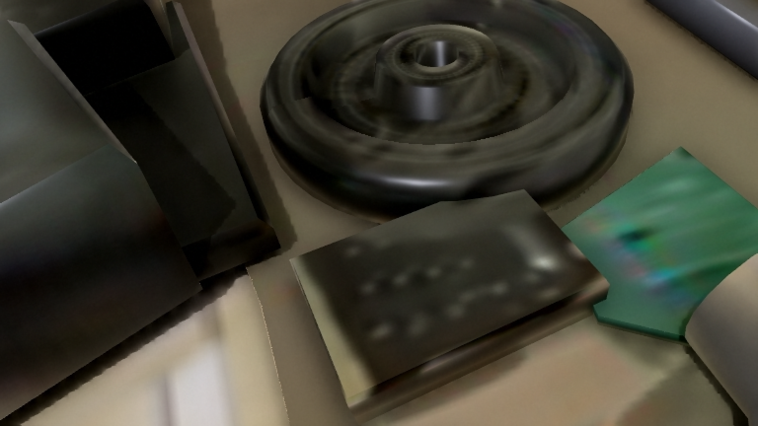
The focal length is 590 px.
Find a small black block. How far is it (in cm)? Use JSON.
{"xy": [434, 264], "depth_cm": 14.1}
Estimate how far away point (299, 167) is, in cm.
17.2
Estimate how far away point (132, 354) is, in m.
0.153
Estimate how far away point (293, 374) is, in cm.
13.9
